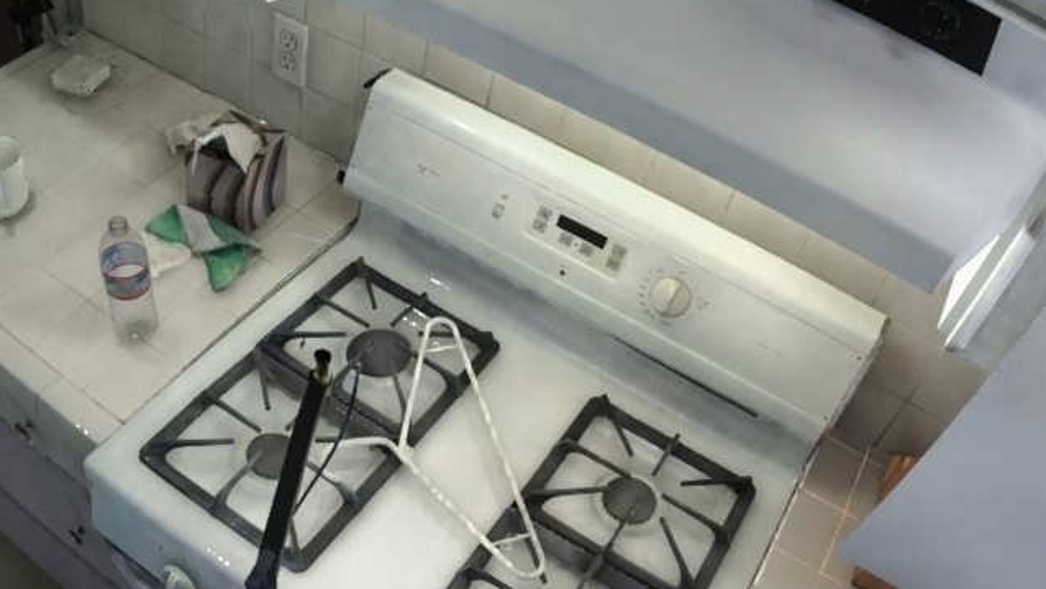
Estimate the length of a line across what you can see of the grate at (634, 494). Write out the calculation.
True span ≈ 25.9 cm
Edge pixels: (552, 447), (729, 548)
Span in pixels = √((729 - 552)² + (548 - 447)²) = 204 px
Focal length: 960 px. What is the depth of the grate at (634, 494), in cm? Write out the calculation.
Distance from the camera = focal length · true span / span in pixels = 960 · 25.9 / 204 = 121.9 cm
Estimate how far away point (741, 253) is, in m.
1.160
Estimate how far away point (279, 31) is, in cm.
137.6
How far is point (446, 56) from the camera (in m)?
1.272
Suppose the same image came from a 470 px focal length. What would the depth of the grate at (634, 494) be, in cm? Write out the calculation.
Distance from the camera = focal length · true span / span in pixels = 470 · 25.9 / 204 = 59.7 cm
